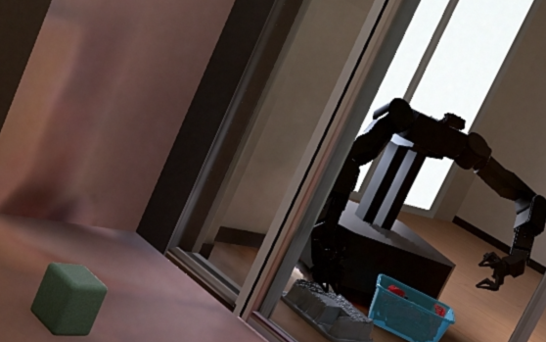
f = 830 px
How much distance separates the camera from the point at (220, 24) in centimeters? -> roughly 268 cm
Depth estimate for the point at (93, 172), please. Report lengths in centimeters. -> roughly 260 cm
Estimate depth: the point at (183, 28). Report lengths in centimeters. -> roughly 259 cm
